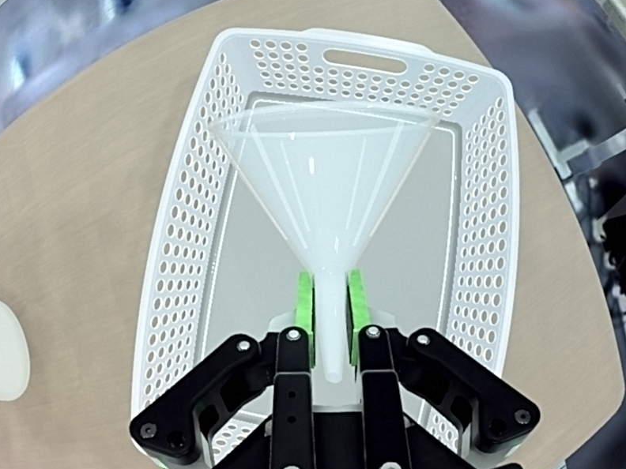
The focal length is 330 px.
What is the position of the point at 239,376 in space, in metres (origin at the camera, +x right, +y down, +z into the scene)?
(-0.028, 0.055, 0.117)

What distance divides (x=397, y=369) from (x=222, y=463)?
0.07 meters

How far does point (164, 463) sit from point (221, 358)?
1.74 inches

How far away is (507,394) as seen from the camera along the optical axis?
0.282 ft

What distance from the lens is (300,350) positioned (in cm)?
11.3

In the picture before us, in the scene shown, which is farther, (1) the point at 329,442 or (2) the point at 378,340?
(2) the point at 378,340

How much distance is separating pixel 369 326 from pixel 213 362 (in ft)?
0.20

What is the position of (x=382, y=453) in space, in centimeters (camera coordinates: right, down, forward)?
(1.8, 5.9, 7.3)

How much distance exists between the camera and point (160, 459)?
0.257 feet

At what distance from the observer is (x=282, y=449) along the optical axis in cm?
7.5

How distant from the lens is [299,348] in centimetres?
11.4

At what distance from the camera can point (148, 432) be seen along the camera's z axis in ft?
0.27

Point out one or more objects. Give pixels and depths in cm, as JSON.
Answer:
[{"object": "white basket", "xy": [247, 276], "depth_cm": 24.5}, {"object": "clear plastic funnel", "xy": [296, 148], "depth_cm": 10.0}]

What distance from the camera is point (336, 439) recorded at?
8.4 centimetres

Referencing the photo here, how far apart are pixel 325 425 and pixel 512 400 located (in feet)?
0.20

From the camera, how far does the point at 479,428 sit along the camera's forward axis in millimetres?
78

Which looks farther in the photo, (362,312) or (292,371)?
(362,312)
